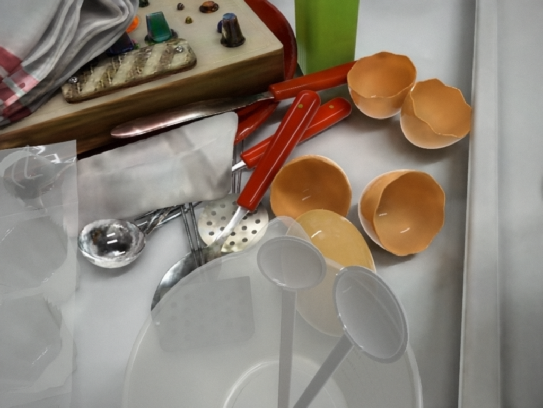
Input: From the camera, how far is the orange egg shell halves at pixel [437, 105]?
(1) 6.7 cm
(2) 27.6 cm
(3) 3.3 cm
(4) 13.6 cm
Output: 2
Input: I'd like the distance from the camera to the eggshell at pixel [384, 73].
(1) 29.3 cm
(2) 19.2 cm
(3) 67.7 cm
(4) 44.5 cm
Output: 1
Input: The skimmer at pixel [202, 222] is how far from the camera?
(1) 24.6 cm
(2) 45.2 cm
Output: 1
